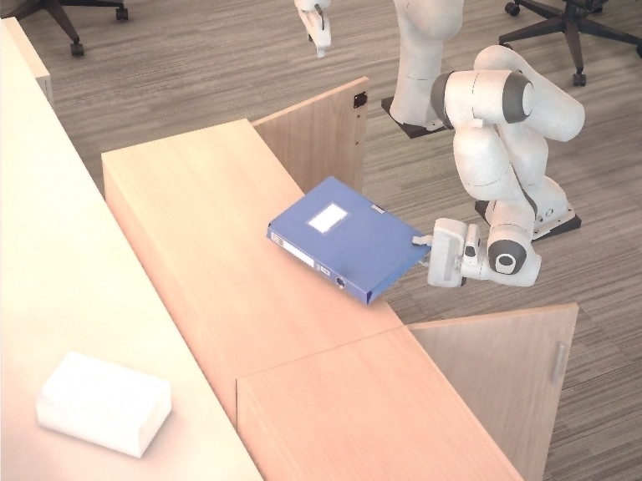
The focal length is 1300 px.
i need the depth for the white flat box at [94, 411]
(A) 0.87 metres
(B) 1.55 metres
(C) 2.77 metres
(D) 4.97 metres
C
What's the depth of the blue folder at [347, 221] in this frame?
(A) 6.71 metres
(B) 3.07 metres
B
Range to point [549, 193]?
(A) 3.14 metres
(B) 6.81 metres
A
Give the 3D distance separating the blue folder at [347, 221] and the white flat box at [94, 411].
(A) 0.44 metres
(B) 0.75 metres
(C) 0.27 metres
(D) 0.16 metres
B
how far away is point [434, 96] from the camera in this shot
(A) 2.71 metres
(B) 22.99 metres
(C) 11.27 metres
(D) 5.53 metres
A
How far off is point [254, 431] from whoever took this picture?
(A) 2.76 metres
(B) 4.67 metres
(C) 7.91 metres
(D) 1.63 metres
A
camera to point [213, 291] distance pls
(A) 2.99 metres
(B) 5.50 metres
A
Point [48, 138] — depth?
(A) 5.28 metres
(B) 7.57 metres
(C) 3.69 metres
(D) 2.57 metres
C
